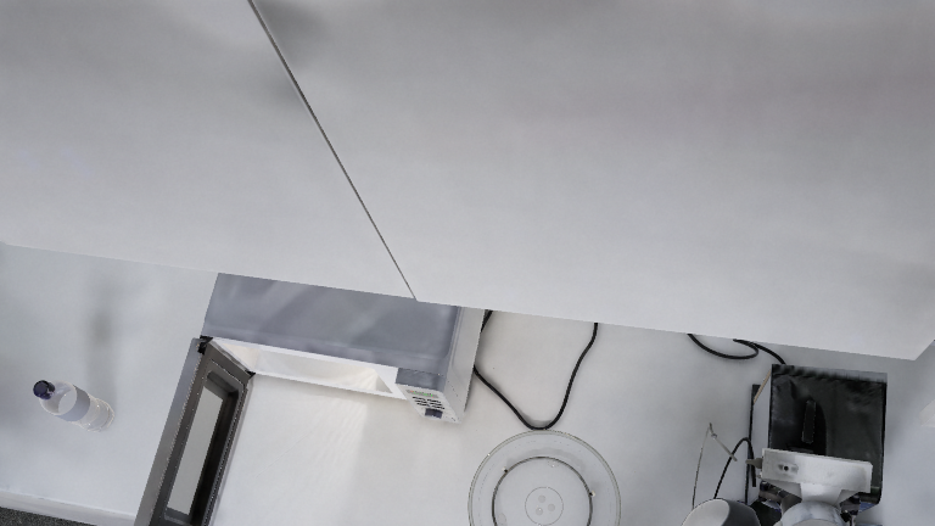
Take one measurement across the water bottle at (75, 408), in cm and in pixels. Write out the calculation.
Real span ≈ 6.3 cm
Endpoints: (69, 422), (85, 390)
Apparent span = sqrt((85 - 69)^2 + (422 - 390)^2) = 36 px
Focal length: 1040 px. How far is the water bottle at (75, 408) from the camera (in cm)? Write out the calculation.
Distance from the camera = focal length * real span / apparent span = 1040 * 6.3 / 36 = 182.0 cm
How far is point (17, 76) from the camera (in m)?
0.927
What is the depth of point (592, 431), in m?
1.878
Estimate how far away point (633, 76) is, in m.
0.740
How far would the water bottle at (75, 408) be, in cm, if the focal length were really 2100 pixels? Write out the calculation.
Distance from the camera = focal length * real span / apparent span = 2100 * 6.3 / 36 = 367.5 cm
